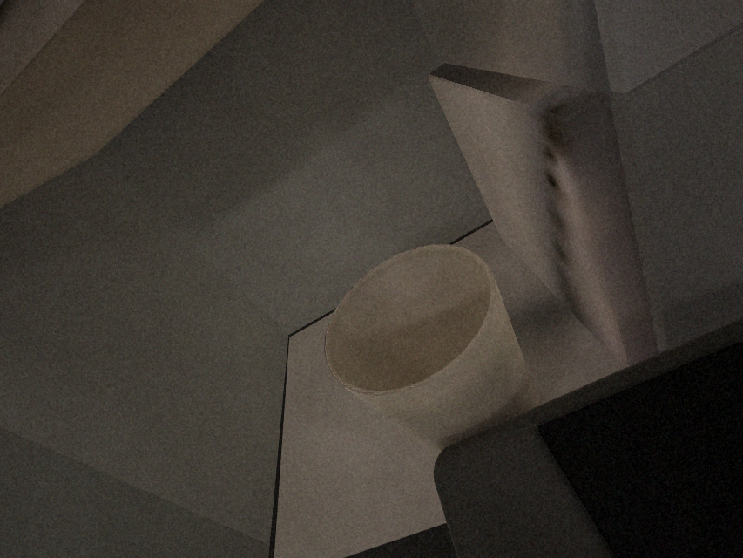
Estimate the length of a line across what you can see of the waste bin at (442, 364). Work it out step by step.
Real size ≈ 21.0 cm
Opposite edges: (347, 389), (506, 310)
Apparent size = √((506 - 347)² + (389 - 310)²) = 178 px
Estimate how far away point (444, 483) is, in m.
0.401
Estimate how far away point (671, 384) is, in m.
0.334
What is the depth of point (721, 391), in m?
0.311
